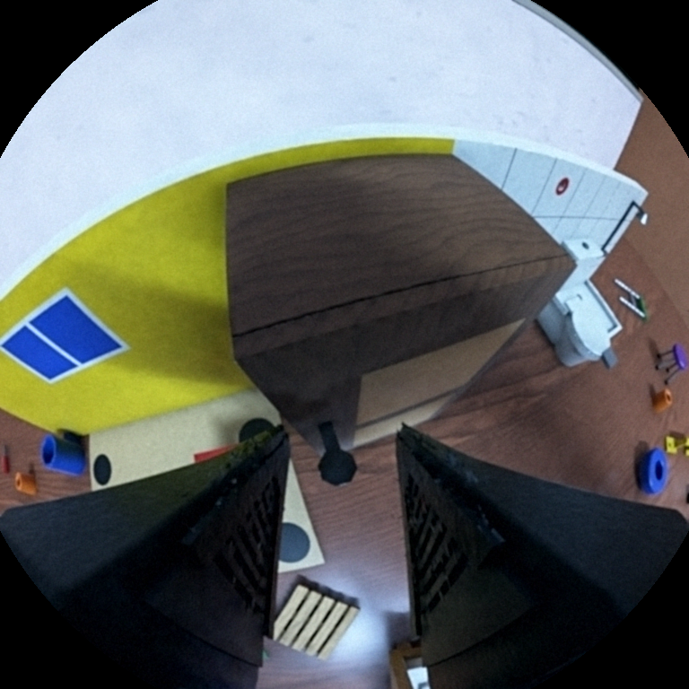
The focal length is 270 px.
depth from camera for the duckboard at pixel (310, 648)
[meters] 0.11 m
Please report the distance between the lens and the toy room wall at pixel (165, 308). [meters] 0.12 m
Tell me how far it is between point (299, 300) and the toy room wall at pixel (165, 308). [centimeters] 11 cm
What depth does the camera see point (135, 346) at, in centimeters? 13 cm
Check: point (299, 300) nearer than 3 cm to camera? no
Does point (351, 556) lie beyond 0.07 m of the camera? yes
